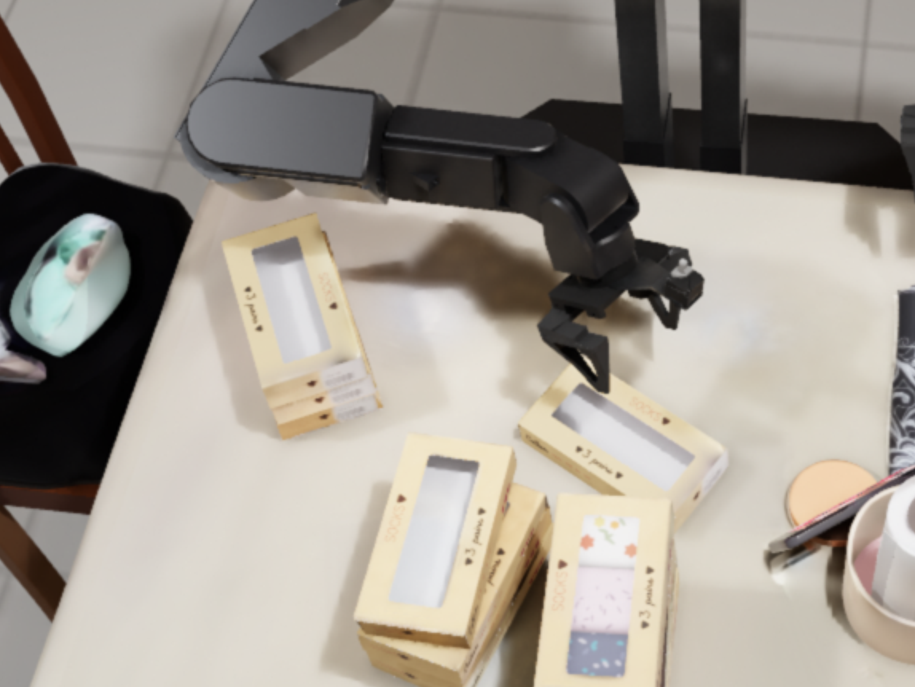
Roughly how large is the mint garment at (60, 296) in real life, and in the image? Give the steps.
True size ≈ 15.6 cm
Edges: (21, 336), (122, 235)
Size in the image = √((122 - 21)² + (336 - 235)²) = 143 px
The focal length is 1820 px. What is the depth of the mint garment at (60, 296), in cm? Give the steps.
Depth = focal length · true size / size in the image = 1820 · 15.6 / 143 = 198.5 cm
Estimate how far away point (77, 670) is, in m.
1.626
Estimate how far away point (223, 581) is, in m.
1.674
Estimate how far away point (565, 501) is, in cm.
152.0
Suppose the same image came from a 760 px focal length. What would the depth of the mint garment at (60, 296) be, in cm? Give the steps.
Depth = focal length · true size / size in the image = 760 · 15.6 / 143 = 82.9 cm
